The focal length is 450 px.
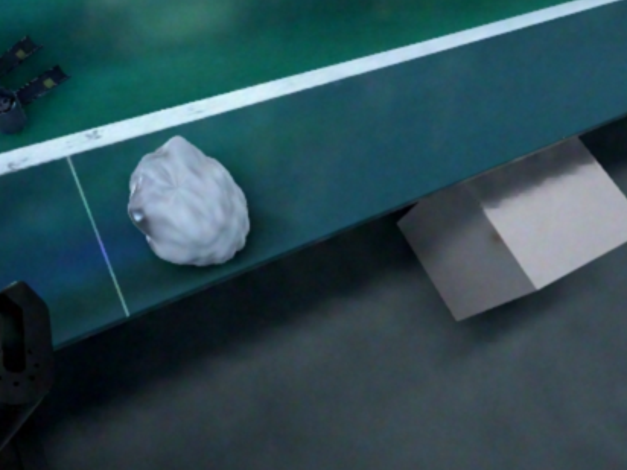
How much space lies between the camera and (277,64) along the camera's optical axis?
40.31 inches

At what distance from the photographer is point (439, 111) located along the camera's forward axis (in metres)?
1.085

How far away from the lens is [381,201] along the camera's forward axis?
943 millimetres

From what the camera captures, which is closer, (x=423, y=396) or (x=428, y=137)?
(x=428, y=137)

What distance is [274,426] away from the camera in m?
1.406

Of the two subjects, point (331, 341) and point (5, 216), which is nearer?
point (5, 216)

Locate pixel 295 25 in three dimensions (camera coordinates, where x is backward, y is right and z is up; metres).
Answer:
(-1.088, -0.046, 0.501)

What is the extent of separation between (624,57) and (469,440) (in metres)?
1.230

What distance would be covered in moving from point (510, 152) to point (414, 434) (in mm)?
949

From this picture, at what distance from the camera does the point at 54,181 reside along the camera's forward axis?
0.768m

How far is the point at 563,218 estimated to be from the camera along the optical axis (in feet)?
4.946

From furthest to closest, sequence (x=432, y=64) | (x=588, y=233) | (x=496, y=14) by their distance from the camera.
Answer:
(x=588, y=233), (x=496, y=14), (x=432, y=64)

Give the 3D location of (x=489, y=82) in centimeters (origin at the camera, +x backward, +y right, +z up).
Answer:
(-116.8, 42.2, 37.1)

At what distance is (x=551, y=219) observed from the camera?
1492mm

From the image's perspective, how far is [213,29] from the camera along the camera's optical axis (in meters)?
1.016

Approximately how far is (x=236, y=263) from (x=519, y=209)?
102.5 centimetres

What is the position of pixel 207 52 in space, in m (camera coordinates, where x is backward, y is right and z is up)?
(-0.985, -0.237, 0.405)

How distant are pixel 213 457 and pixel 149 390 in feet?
0.911

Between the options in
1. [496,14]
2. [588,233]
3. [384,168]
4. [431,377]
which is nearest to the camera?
[384,168]

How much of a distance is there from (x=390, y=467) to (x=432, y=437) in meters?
0.181

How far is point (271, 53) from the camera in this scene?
1032 millimetres

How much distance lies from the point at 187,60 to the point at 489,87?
2.371 feet

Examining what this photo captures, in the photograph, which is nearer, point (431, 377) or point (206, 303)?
point (206, 303)
